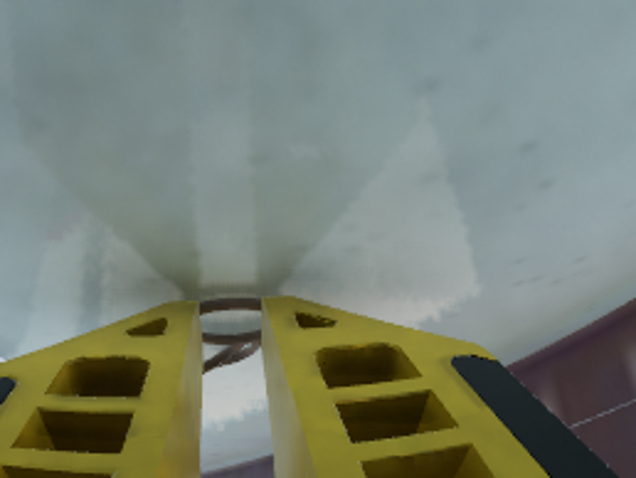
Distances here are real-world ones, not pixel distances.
Operator: I want to know how far the point at (361, 348) is from the point at (289, 363). Tell me briefly.
Robot: About 1.0 centimeters, straight-line.
Operator: I want to know how far the point at (464, 346) is from the point at (393, 343). Tell me briefly.
Robot: About 0.9 centimeters, straight-line.
Operator: I want to know how far the point at (267, 301) is from the point at (102, 392). Tell me briefly.
Robot: About 2.8 centimeters, straight-line.
Operator: What's the camera's distance to the point at (393, 343)? Answer in a sentence.
Robot: It's roughly 7.5 centimeters from the lens.
Operator: Say the depth of the point at (361, 348). Tell me briefly.
Robot: Depth: 7.5 centimeters.
Operator: How far away does the point at (267, 301) sit from the point where this was shot? Tell me briefly.
Robot: 8.9 centimeters, roughly.
Operator: Tell me the distance from the camera to the point at (102, 392). Answer in a sentence.
Robot: I'd say 7.4 centimeters.
Operator: camera to the point at (282, 306) distance pls
Tell me briefly.
Robot: Roughly 8.7 centimeters.
